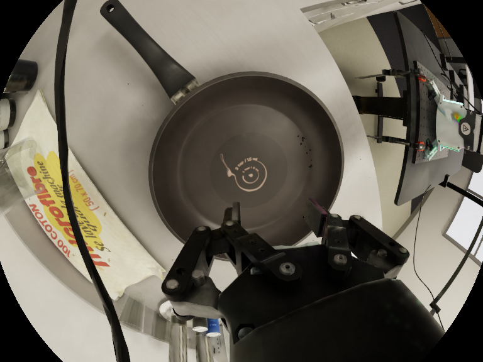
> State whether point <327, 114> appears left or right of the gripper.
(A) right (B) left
(A)
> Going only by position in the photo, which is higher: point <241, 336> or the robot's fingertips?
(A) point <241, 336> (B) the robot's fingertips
(B)
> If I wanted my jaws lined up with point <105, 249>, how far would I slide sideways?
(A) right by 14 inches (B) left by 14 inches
(B)
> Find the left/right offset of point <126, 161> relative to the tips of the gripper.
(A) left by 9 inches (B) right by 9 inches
(A)
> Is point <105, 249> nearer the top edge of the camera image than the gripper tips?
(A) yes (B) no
(B)
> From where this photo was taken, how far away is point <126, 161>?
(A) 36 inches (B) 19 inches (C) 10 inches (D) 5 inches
(C)
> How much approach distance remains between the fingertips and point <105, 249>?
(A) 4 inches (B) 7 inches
(A)
